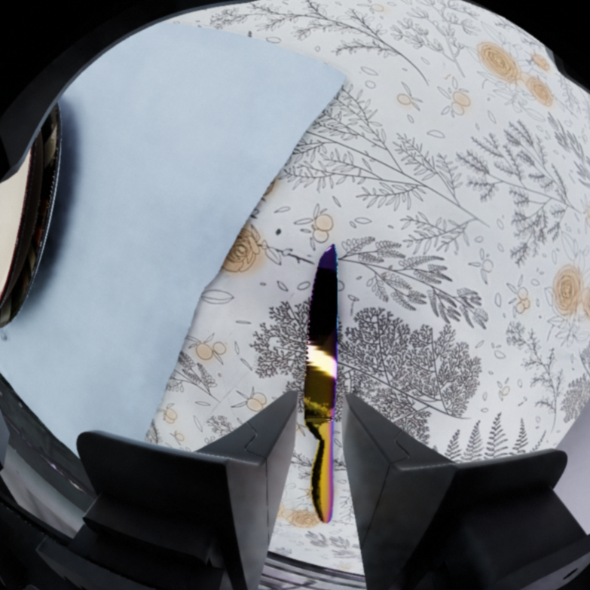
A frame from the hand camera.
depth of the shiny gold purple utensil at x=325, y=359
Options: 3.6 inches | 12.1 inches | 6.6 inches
6.6 inches
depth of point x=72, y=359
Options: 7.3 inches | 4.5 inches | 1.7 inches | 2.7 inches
7.3 inches
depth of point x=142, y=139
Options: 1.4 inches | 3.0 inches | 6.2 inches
6.2 inches
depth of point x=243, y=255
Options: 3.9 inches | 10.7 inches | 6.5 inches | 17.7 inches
6.5 inches
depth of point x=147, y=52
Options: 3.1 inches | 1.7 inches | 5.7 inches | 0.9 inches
5.7 inches
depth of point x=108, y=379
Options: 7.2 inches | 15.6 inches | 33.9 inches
7.2 inches
